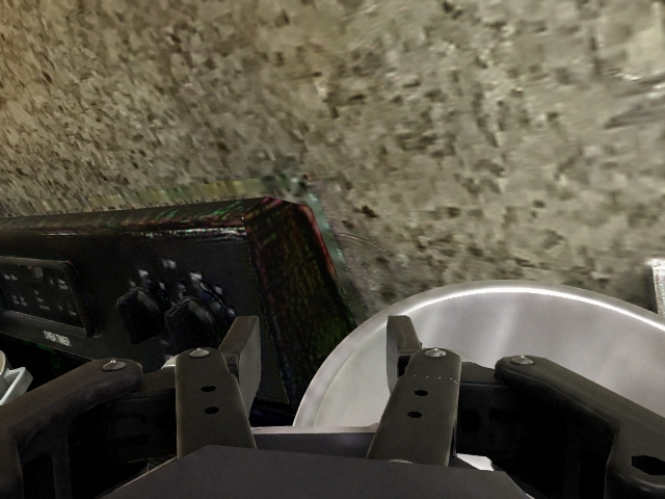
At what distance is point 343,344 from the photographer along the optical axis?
0.785 feet

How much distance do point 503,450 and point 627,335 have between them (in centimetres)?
16.3

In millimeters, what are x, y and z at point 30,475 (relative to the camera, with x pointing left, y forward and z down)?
(58, 110, 44)

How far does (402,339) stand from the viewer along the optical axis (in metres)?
0.153

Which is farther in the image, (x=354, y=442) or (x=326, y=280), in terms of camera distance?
(x=326, y=280)

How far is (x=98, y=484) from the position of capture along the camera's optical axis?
0.407 feet

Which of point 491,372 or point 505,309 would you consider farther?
point 505,309

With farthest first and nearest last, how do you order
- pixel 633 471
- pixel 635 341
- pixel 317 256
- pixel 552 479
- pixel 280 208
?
1. pixel 317 256
2. pixel 280 208
3. pixel 635 341
4. pixel 552 479
5. pixel 633 471

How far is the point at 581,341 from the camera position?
0.275 meters

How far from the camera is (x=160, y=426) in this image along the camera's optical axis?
0.423 ft

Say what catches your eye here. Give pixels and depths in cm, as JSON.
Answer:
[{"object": "burner knob", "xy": [191, 327], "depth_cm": 42.3}]

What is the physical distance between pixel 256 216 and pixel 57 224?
287 millimetres

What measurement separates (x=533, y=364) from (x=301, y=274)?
0.302 meters

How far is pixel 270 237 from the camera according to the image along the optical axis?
1.306 ft

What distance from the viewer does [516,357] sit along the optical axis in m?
0.134

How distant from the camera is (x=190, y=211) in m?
0.435

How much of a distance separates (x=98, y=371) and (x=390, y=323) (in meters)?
0.082

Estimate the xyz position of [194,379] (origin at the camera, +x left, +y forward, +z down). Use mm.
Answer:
(27, 111, 25)
